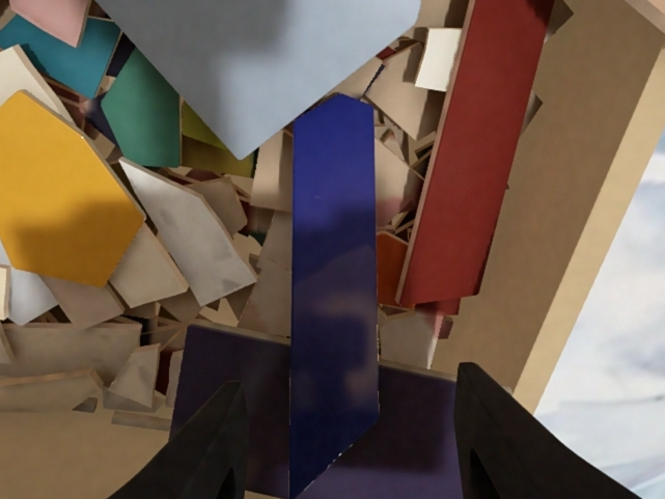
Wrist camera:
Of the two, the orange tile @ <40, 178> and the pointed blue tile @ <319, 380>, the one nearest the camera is the pointed blue tile.
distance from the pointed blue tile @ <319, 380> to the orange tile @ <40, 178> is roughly 4.1in
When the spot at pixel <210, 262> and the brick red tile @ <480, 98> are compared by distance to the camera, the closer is the brick red tile @ <480, 98>.
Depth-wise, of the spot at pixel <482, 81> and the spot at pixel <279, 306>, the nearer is the spot at pixel <482, 81>.
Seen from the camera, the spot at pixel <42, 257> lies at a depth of 7.8in.
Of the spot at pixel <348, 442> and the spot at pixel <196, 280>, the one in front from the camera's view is the spot at pixel <348, 442>.
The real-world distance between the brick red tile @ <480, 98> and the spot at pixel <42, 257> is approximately 5.7in.
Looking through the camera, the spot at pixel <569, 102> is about 6.8in away.
